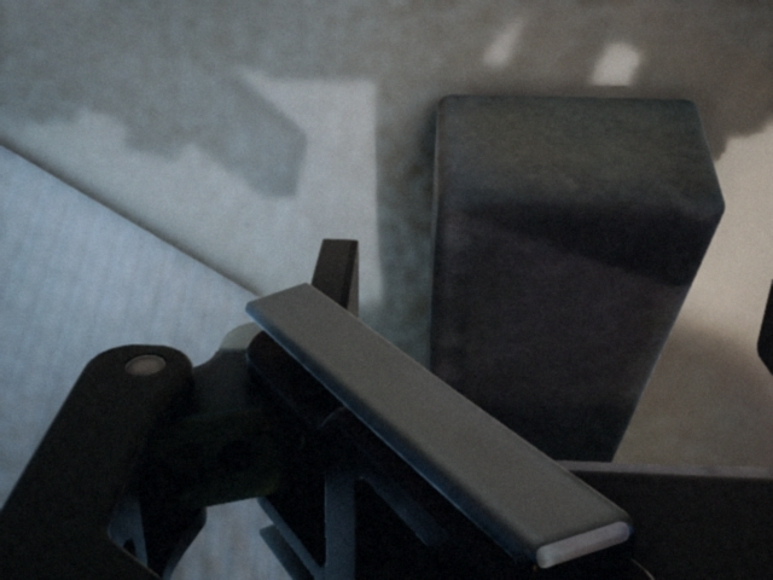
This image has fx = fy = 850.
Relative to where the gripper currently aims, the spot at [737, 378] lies 6.4 cm to the right and 5.7 cm down.
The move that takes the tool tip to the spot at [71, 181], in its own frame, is 10.3 cm to the left, 1.1 cm up and 1.9 cm forward.
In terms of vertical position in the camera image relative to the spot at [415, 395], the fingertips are further up.
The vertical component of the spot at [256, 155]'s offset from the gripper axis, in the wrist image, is 1.9 cm up.
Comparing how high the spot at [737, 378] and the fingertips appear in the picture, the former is lower.
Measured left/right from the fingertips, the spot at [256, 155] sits 6.1 cm to the left.
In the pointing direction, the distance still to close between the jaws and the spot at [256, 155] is 1.6 cm.
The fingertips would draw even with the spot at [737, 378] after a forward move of 5.2 cm.
